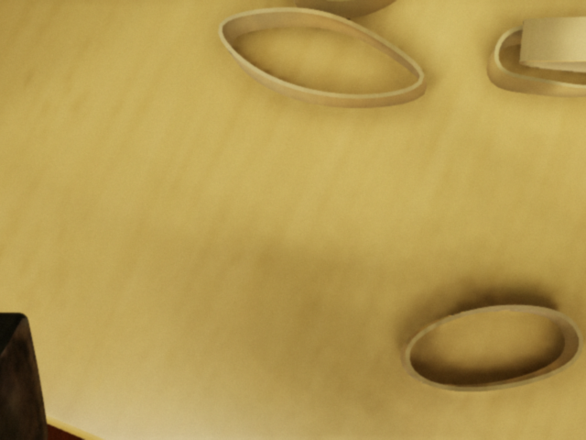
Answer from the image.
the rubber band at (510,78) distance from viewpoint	24.0 centimeters
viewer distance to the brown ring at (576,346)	22.7 centimeters
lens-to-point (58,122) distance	25.3 centimeters
